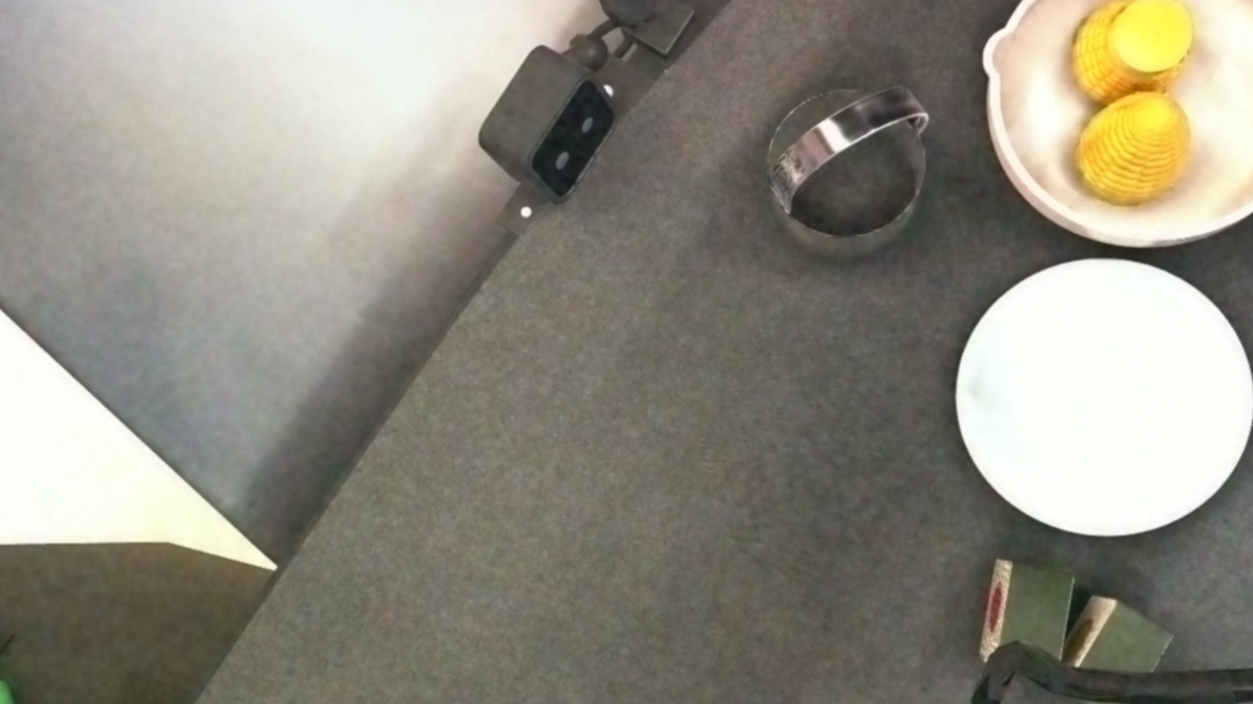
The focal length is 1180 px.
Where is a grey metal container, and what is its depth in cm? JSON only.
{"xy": [894, 118], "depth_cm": 39.1}
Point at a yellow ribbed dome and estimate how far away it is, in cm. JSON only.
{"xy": [1111, 164], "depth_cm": 42.3}
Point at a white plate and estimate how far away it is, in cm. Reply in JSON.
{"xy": [1075, 416], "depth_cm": 44.0}
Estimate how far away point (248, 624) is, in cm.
49.7
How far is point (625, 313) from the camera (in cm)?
47.8
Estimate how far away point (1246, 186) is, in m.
0.424
